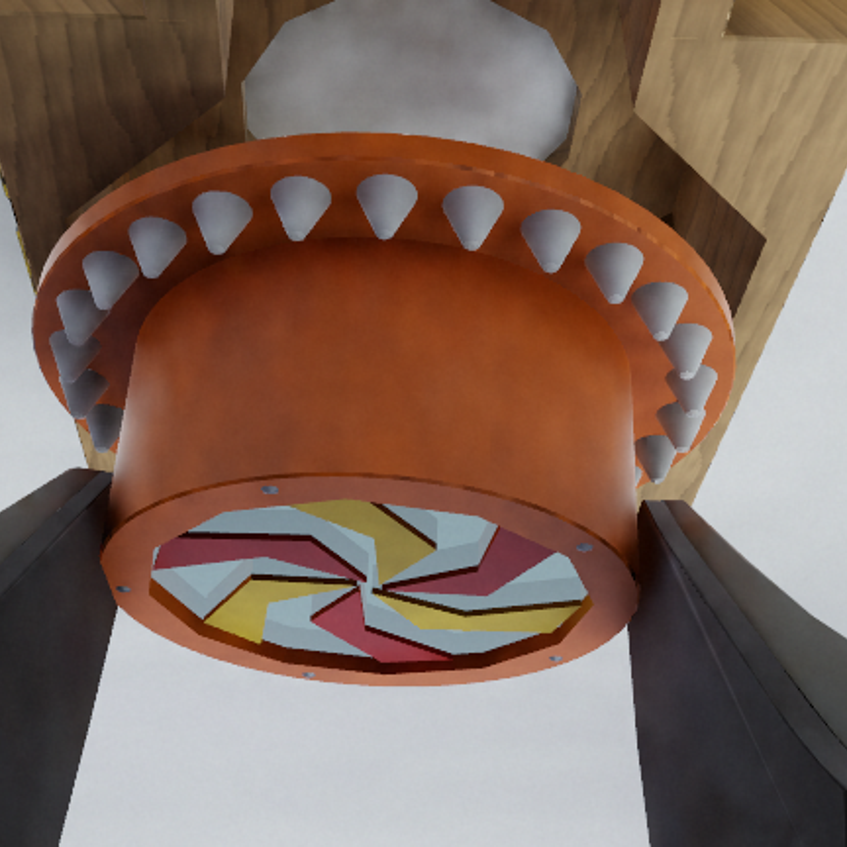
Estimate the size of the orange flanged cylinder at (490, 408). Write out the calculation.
Physical span ≈ 7.7 cm
Edge pixels: (65, 408), (724, 408)
Span in the image = 724 − 65 = 659 px
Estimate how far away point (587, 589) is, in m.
0.14
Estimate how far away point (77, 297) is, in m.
0.14
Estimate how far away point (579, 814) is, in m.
0.47
